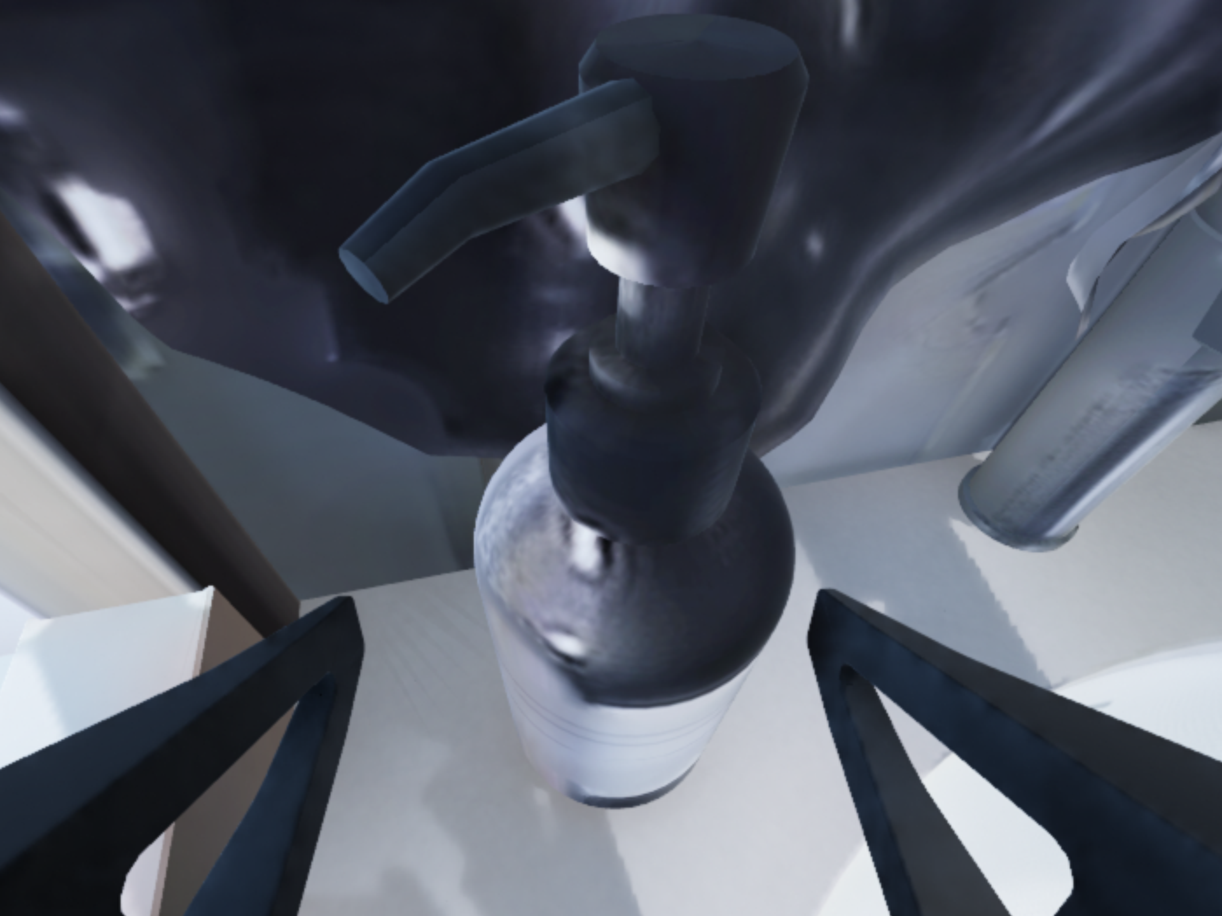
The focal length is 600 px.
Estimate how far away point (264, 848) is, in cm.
9.2
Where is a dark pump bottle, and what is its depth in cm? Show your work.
Pixel: (569, 609)
Edges: (484, 605), (768, 639)
Size in the image = sqrt((768 - 484)^2 + (639 - 605)^2) = 286 px
Real size: about 4.8 cm
Distance = focal length * real size / size in the image = 600 * 4.8 / 286 = 10.1 cm
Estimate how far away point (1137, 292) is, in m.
0.17
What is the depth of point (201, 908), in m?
0.09
